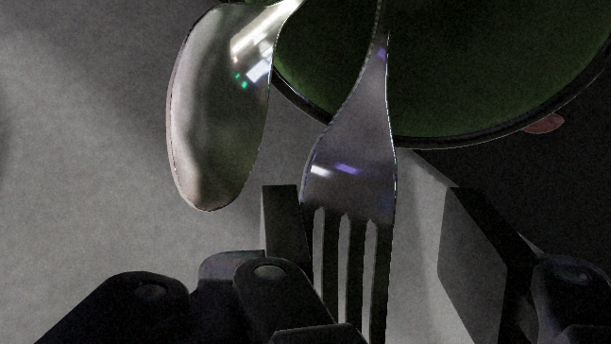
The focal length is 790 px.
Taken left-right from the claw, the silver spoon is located 28 mm left.
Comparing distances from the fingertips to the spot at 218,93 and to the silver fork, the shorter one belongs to the silver fork.
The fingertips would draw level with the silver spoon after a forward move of 12 mm.
